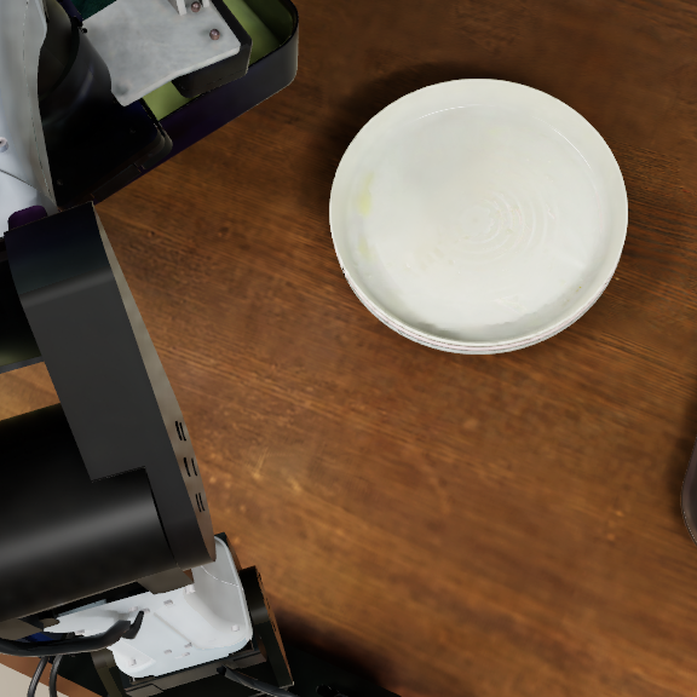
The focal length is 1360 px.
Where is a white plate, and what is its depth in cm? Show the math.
Position in the image: (488, 226)
Edges: (329, 212), (627, 212)
Span in the image = 627 - 329 = 298 px
Real span ≈ 18.5 cm
Distance = focal length × real span / span in the image = 1360 × 18.5 / 298 = 84.4 cm
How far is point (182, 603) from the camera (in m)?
0.509
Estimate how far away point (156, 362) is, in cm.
42.2
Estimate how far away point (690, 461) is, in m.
0.801
